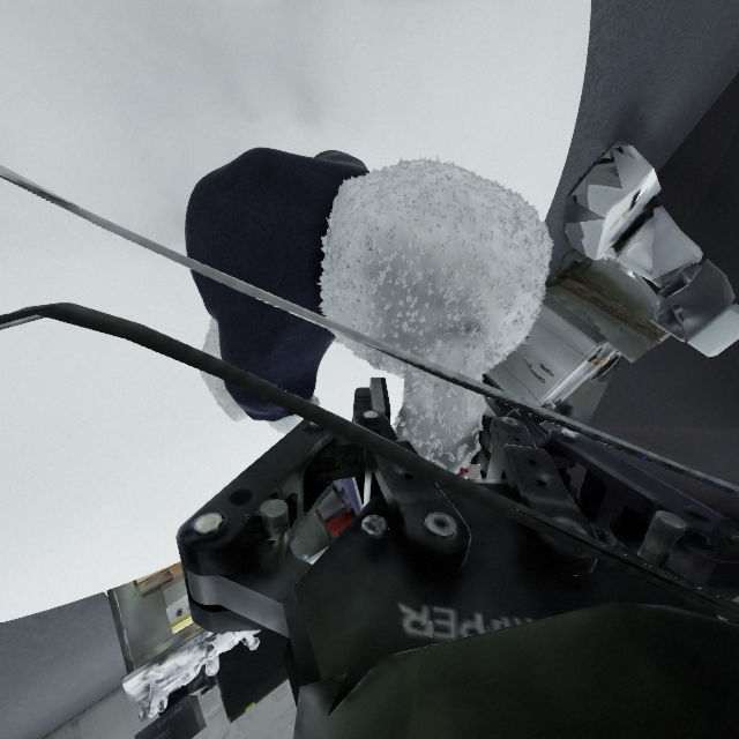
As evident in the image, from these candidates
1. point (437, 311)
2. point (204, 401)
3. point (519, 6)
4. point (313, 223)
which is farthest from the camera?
point (204, 401)

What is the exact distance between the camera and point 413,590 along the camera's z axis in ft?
0.21

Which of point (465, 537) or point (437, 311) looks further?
point (437, 311)

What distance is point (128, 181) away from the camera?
260 mm

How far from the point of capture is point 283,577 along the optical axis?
2.86 inches

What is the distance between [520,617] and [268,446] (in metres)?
0.67

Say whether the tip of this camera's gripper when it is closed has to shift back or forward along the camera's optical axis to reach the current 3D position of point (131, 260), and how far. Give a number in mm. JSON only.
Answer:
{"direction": "forward", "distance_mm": 128}

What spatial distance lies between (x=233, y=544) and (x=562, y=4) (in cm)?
56.7

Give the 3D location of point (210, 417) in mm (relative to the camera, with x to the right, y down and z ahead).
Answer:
(-232, 70, 513)

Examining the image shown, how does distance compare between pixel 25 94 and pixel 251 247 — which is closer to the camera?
pixel 251 247

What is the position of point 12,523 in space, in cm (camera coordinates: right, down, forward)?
(-43.8, 18.9, 43.1)

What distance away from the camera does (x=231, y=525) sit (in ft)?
0.24

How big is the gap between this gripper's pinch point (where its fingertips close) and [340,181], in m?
0.12

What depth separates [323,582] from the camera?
66mm

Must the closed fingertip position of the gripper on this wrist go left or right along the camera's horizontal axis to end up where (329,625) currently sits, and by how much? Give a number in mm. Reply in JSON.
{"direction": "left", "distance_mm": 30}

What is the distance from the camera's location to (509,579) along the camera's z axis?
6.9 cm

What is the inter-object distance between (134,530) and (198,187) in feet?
2.13

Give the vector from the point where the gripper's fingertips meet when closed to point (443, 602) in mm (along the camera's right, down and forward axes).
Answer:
(-10, 28, -108)

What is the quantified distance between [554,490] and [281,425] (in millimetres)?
184

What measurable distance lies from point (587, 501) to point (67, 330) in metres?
0.40

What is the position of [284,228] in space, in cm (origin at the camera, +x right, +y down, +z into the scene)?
(-4.0, -6.7, 16.6)

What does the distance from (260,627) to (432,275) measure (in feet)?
0.38

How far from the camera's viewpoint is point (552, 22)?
0.38 m

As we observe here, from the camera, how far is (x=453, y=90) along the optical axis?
1.204 feet

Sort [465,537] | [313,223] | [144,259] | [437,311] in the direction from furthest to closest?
1. [144,259]
2. [313,223]
3. [437,311]
4. [465,537]

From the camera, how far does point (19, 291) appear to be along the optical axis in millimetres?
268

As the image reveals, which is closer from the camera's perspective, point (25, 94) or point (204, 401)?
point (25, 94)
